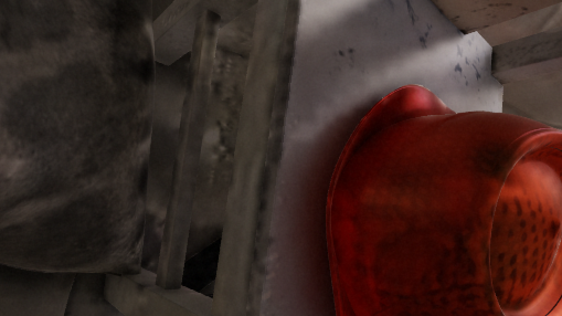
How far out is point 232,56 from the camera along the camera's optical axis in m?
0.52

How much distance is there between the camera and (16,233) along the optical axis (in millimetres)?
258

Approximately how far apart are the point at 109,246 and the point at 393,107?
24.9cm

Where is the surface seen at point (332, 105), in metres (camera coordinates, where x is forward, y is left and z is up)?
(0.191, -0.033, 0.027)

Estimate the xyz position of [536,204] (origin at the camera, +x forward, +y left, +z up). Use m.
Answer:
(0.156, -0.137, -0.025)

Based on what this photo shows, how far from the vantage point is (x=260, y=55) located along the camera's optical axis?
0.734 ft

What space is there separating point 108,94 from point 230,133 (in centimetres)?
20.4

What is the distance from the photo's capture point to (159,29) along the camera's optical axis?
0.40 m

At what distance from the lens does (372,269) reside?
154 mm

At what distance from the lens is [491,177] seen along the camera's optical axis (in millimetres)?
136

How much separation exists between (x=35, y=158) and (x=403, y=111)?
0.680 ft

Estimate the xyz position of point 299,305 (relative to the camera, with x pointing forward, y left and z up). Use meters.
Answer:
(0.167, -0.013, -0.074)

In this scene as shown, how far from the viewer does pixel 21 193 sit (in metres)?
0.23

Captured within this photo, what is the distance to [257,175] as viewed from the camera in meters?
0.20

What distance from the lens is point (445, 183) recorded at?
0.474ft
